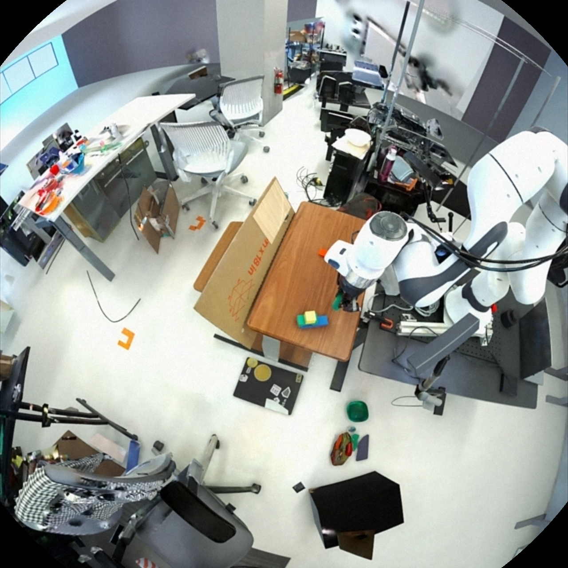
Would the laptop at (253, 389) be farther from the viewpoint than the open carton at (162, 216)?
No.
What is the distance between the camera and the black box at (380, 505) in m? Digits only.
0.78
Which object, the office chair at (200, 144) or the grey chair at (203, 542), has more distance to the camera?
office chair
